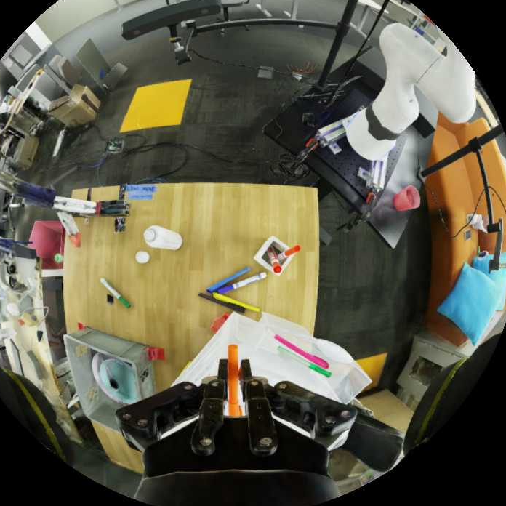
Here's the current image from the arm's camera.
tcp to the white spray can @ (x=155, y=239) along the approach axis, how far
approximately 23.6 centimetres

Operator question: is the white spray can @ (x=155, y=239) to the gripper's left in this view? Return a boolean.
true

